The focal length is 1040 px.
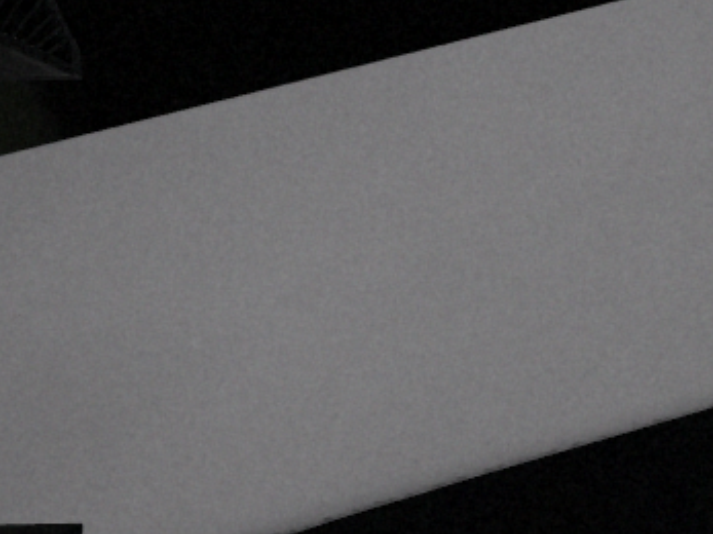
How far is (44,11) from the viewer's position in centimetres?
17.4

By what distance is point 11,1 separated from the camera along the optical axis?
16.3 centimetres

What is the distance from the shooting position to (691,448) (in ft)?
1.332

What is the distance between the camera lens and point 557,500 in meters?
0.384

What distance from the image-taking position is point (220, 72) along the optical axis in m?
0.834

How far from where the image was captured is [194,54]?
828mm

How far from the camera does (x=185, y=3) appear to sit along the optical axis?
827mm

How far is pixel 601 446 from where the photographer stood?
0.392 metres

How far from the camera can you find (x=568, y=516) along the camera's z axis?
0.386 meters
